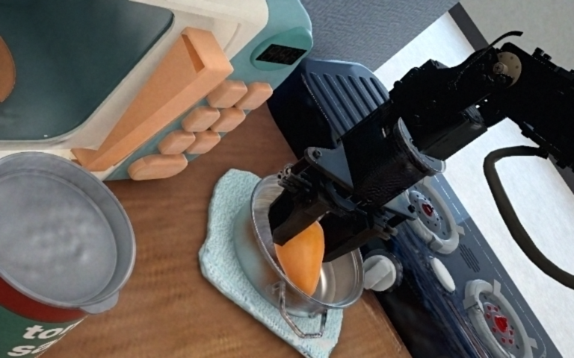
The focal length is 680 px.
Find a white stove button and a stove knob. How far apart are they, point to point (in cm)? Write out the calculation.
White stove button: pixel (441, 272), depth ≈ 53.2 cm
Stove knob: pixel (378, 265), depth ≈ 51.9 cm
Difference in the image plane ≈ 5.2 cm
Depth difference = 53.2 − 51.9 = 1.3 cm
Distance = √(difference in the image plane² + depth difference²) = √(5.2² + 1.3²) = 5.4 cm
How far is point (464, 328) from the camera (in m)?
0.521
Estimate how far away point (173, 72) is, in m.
0.305
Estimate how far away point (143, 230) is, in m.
0.400
